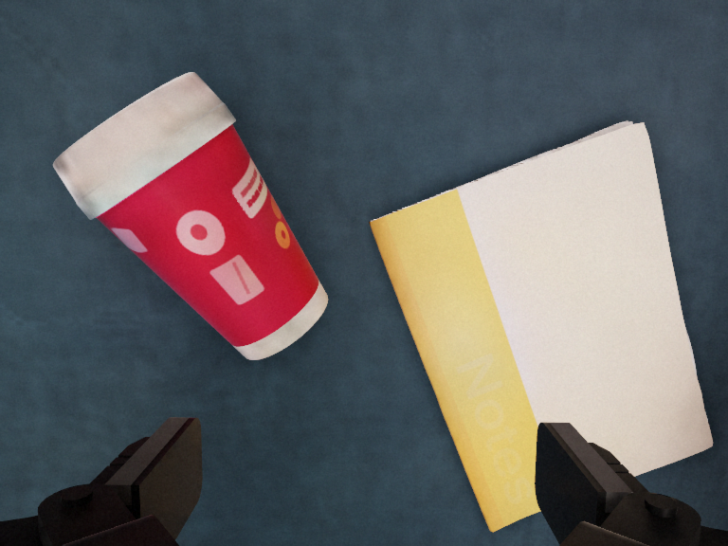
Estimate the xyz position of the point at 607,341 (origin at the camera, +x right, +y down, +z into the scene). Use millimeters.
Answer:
(140, 39, 319)

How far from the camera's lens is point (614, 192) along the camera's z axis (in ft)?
0.953

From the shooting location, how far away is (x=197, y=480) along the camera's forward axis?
0.139 metres

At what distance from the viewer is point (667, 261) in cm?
30.4

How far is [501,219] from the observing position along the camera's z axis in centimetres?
29.6

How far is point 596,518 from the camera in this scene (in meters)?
0.104

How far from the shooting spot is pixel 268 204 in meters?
0.253

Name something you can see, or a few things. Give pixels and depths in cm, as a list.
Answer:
- paper cup (235,242): 23.7 cm

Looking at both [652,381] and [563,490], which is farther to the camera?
[652,381]

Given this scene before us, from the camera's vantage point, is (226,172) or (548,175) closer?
(226,172)

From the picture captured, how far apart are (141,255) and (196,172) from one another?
4.7cm

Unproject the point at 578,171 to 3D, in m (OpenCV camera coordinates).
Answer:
(0.111, -0.053, 0.287)

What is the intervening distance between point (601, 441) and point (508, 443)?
0.187 ft

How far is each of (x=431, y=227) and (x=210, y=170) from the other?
0.122 meters

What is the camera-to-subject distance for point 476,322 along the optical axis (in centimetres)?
31.2

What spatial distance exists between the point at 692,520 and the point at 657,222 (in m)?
0.238

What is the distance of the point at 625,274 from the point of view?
12.08 inches

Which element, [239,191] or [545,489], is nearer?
[545,489]
